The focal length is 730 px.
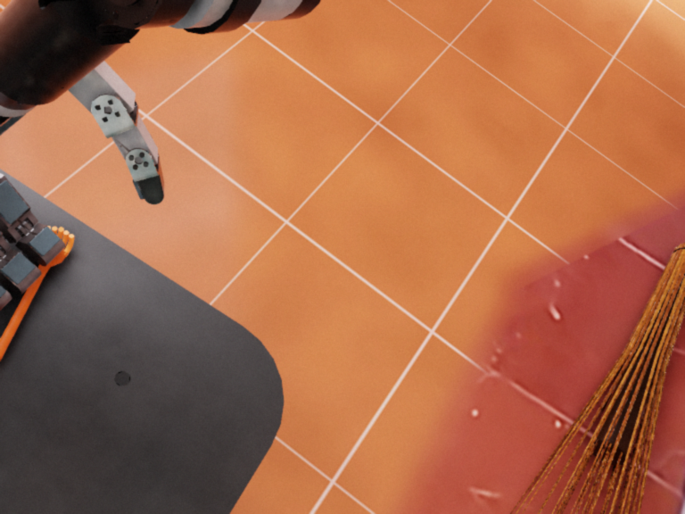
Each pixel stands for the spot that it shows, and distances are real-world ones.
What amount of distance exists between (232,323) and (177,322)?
1.95 inches

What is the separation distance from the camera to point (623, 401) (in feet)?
3.76

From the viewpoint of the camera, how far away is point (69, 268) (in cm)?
64.7

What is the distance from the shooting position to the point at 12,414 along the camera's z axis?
1.892 feet

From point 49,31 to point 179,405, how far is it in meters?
0.36

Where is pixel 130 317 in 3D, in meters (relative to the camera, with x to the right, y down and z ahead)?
(-0.187, 0.053, 0.642)

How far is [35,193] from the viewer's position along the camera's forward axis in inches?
26.45

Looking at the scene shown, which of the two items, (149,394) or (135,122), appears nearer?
(135,122)

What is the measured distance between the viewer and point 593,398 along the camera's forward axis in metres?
1.19

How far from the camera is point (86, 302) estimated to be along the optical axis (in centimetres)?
63.7

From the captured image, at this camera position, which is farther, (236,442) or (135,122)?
(236,442)

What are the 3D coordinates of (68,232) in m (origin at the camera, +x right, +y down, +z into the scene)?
(-0.243, -0.022, 0.646)

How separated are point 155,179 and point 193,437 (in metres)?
0.22

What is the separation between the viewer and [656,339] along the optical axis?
124.2 cm

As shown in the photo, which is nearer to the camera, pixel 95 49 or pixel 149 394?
pixel 95 49

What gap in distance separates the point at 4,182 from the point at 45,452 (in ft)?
0.73

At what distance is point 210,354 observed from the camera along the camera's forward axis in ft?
2.12
